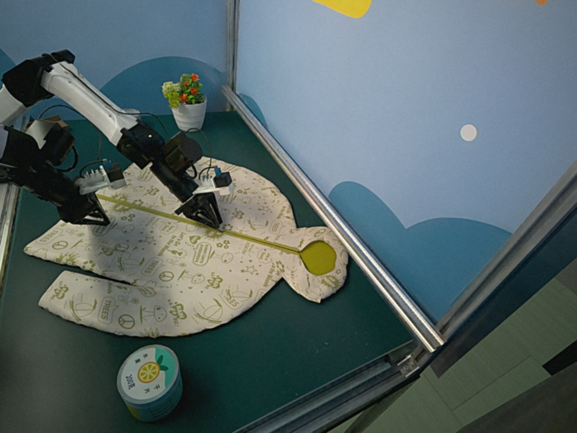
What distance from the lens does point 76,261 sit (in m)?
0.648

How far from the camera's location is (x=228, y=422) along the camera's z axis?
490mm

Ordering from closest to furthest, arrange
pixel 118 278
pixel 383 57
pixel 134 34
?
pixel 383 57 < pixel 118 278 < pixel 134 34

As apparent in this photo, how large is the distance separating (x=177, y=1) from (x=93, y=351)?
3.663ft

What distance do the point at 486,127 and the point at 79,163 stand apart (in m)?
1.030

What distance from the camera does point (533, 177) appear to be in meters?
0.414

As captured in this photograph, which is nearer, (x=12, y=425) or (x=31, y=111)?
(x=12, y=425)

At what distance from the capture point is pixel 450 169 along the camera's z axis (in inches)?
20.48

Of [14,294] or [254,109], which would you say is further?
[254,109]

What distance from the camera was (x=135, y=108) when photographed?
1.229 m

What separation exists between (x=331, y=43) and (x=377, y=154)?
29.0 centimetres

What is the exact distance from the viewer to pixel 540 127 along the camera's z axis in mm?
396

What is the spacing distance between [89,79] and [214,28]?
1.615 ft

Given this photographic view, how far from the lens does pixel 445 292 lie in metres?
0.576

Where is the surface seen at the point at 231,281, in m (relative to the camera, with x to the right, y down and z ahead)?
(-0.126, 0.141, 0.674)

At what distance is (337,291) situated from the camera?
28.09 inches

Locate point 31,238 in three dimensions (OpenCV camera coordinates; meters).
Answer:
(-0.579, 0.050, 0.695)
